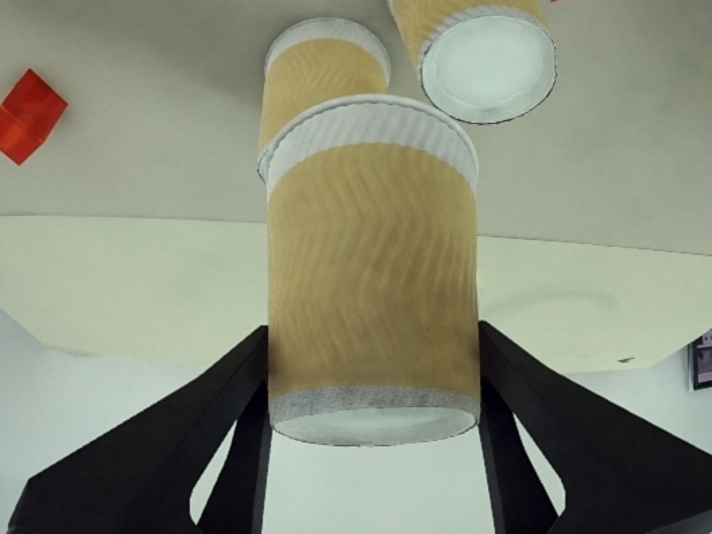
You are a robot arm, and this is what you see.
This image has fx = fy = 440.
> What distance is the paper cup at (x=465, y=45) from the camera at? In centimeters, please.
13.7 cm
> For this image, determine the depth of the red block at (x=10, y=122). In centimeters, please.
19.9 cm
> Would you say the spot at pixel (x=277, y=23) or the spot at pixel (x=422, y=212) is farther from the camera?
the spot at pixel (x=277, y=23)
> How far is it from the paper cup at (x=465, y=45) over to the red block at (x=10, y=122)? In centimeters, please.
25.7 cm
